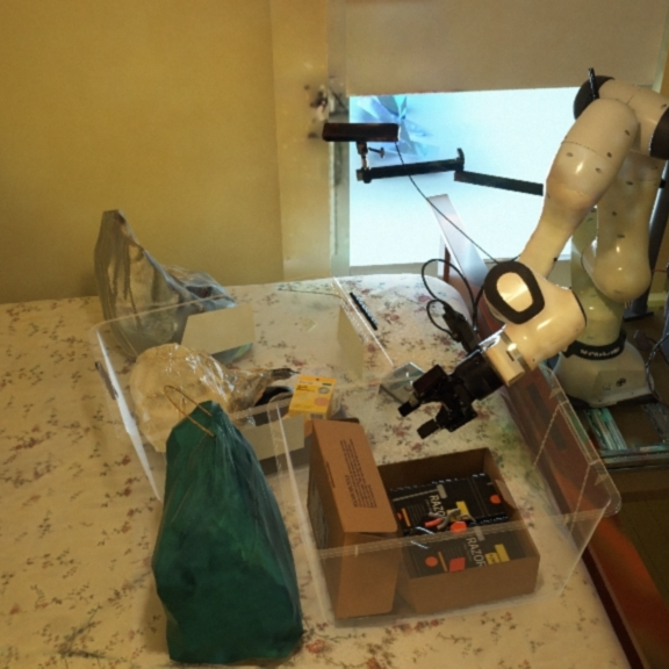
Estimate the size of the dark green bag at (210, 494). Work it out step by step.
True size ≈ 43.3 cm
Edges: (195, 401), (239, 662)
Size in pixels = √((239 - 195)² + (662 - 401)²) = 265 px
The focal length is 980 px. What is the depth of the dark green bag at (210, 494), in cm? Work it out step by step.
Distance from the camera = focal length × true size / size in pixels = 980 × 43.3 / 265 = 160.1 cm
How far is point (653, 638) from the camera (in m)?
1.570
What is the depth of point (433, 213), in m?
2.678
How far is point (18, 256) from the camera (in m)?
2.717
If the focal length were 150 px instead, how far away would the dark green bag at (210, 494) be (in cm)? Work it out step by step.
Distance from the camera = focal length × true size / size in pixels = 150 × 43.3 / 265 = 24.5 cm
